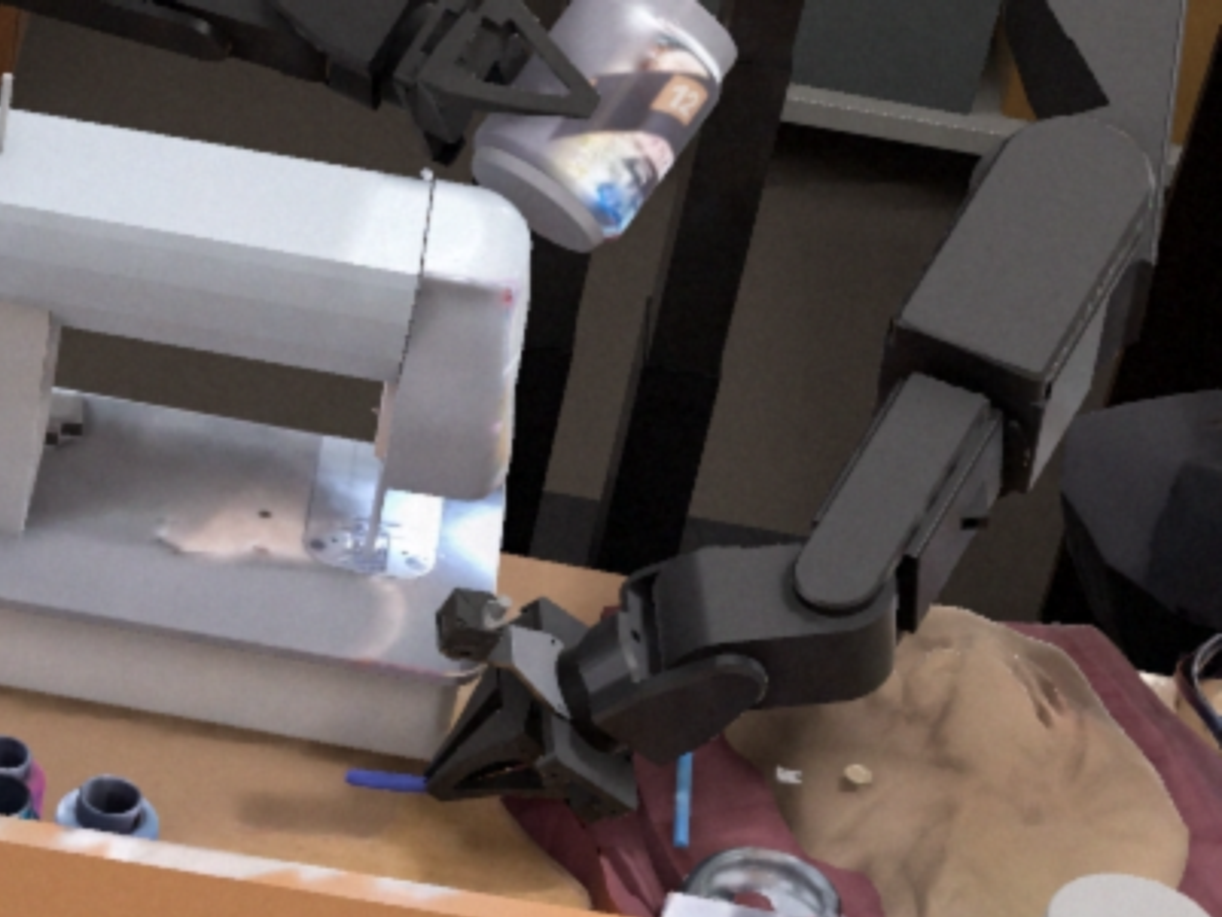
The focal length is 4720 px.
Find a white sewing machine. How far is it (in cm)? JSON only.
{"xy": [284, 546], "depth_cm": 243.7}
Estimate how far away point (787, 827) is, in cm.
237.2
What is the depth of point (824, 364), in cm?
408.0
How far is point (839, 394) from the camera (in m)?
4.046
